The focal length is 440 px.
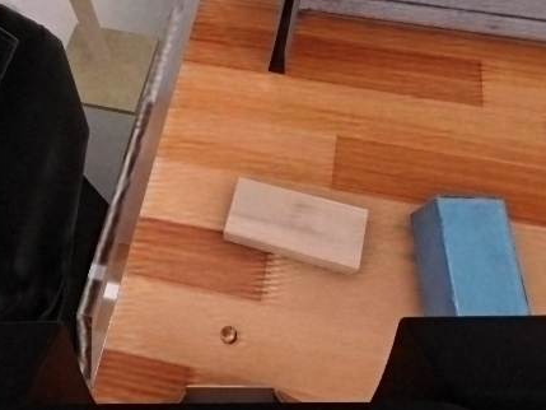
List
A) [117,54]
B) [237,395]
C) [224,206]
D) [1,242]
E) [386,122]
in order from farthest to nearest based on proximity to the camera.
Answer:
[117,54], [1,242], [386,122], [224,206], [237,395]

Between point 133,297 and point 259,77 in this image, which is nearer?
point 133,297

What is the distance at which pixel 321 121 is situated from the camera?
234 mm

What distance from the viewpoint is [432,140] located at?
237 mm

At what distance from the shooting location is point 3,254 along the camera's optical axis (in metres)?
0.324

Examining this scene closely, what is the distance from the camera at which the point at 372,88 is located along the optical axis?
0.244 meters

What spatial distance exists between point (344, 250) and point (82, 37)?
840 millimetres

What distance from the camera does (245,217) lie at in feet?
0.651

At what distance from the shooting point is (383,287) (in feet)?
0.693

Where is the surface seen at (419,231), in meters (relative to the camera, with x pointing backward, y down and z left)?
(-0.212, 0.011, -0.064)

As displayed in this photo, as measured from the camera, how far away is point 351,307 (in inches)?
8.15

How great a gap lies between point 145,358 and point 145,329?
0.038ft

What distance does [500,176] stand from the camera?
235 mm

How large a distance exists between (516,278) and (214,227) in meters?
0.123

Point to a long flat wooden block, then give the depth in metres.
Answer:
(311, 226), 0.201 metres

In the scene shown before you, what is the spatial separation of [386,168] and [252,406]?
0.202 meters

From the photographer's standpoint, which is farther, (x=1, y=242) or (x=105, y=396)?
(x=1, y=242)

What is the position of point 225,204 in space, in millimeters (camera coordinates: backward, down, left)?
(-215, -1, 24)
